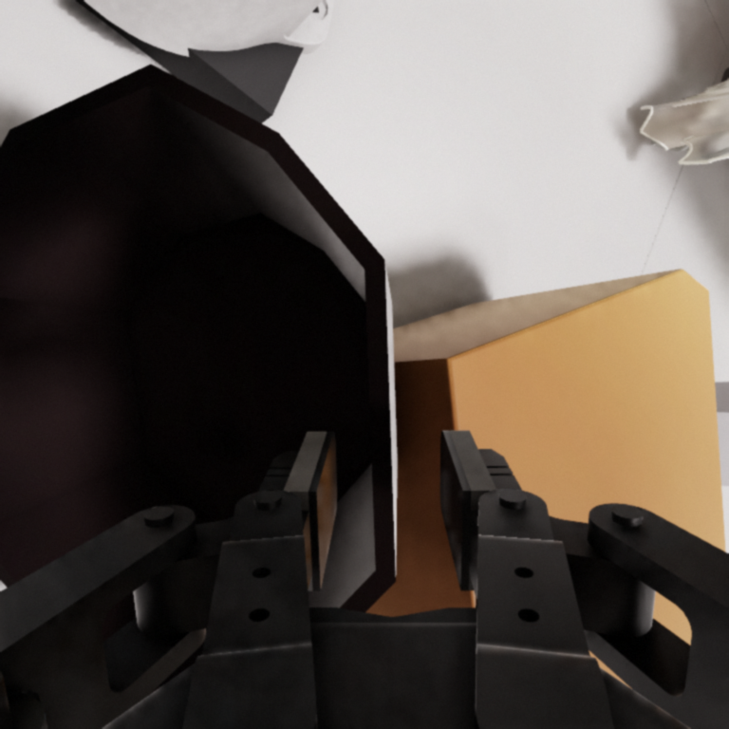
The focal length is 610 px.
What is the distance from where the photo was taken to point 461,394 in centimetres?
21.7

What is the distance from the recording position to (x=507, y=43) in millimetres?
479

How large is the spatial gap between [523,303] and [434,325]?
5.2 cm

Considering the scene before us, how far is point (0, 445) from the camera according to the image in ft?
0.830

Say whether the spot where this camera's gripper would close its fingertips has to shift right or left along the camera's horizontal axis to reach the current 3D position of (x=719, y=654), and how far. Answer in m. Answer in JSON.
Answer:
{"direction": "right", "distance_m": 0.042}

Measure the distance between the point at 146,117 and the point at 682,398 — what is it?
278mm

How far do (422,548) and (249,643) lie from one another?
17.5cm

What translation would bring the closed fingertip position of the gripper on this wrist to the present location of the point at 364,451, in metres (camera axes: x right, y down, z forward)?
(-0.006, 0.006, 0.089)

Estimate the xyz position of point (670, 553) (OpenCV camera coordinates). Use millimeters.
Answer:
(47, 29, 94)

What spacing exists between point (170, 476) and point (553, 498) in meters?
0.170

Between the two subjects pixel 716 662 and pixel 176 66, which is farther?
pixel 176 66

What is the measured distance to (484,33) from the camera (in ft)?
1.519

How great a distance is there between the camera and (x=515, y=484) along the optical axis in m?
0.130

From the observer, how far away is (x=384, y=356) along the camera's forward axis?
16.5cm

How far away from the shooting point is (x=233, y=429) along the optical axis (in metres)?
0.266

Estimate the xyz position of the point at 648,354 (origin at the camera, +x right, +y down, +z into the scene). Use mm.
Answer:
(137, -5, 295)

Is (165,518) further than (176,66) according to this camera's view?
No

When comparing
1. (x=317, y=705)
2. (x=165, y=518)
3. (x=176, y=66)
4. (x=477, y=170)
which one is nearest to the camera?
(x=317, y=705)

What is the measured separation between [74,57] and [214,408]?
0.178m

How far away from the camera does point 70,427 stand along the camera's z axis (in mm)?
270

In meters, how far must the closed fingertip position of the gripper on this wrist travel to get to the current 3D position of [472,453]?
0.025

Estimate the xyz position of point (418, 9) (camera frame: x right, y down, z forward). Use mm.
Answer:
(37, -245, 422)

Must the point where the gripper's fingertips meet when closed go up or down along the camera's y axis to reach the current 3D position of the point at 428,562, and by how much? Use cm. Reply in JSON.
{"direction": "down", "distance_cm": 4.7}

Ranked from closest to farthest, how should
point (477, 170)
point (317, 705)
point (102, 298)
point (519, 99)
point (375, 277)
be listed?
point (317, 705), point (375, 277), point (102, 298), point (477, 170), point (519, 99)

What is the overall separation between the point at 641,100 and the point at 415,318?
380 millimetres

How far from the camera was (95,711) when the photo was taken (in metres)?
0.090

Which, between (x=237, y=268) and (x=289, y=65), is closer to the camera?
(x=237, y=268)
